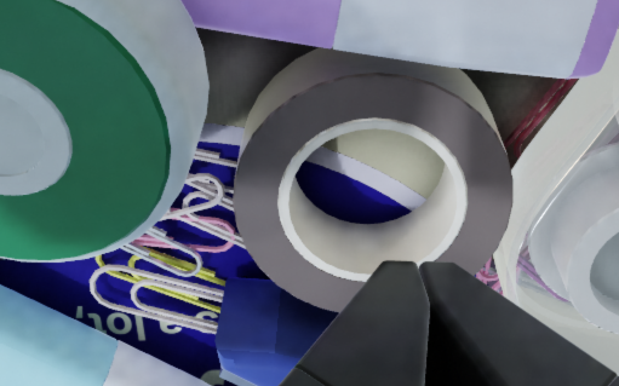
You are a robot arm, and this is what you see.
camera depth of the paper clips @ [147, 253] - 6 inches
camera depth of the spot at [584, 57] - 5 inches
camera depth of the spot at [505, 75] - 6 inches
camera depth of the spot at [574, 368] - 3 inches
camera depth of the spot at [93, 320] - 6 inches
